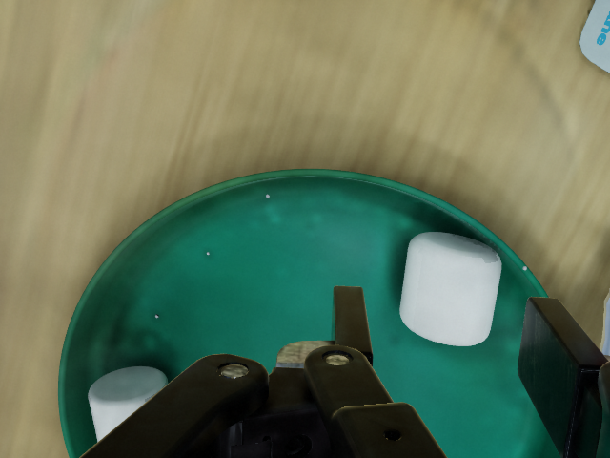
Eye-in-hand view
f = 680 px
fingertips to the spot at (479, 424), forward component along the approach axis only? Use inches. Number only.
2.8
State whether the spot at (516, 316) appears left or right of the gripper.
right
fingertips to the spot at (516, 316), forward component along the approach axis only? Use inches. Number only.
2.8
From the fingertips, how far forward (along the gripper axis) is the spot at (177, 343)? Use inches. Number only.
2.9
To center the spot at (479, 424) on the gripper's axis, what sideways and vertical motion is required? Use inches. Number only. Positive means right and up.
(1.1, -2.9)
In this picture, the spot at (177, 343) is left of the gripper or right?
left
wrist camera vertical offset from the gripper's centerline to the spot at (177, 343)
Use inches. Number only. Positive means up.
-1.7
